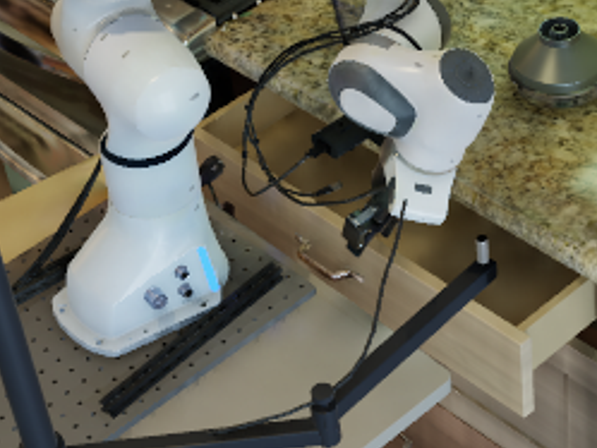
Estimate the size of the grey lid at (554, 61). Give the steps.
Real size ≈ 12.0 cm
Edges: (528, 36), (593, 100)
Apparent size = √((593 - 528)² + (100 - 36)²) = 91 px
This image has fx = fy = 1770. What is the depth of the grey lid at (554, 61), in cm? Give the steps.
Distance from the camera = focal length · real size / apparent size = 1770 · 12.0 / 91 = 233.4 cm
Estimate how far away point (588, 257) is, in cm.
210.0
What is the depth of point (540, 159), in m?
2.243
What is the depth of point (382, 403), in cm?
203.7
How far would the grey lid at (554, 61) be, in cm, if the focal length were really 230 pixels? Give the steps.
Distance from the camera = focal length · real size / apparent size = 230 · 12.0 / 91 = 30.3 cm
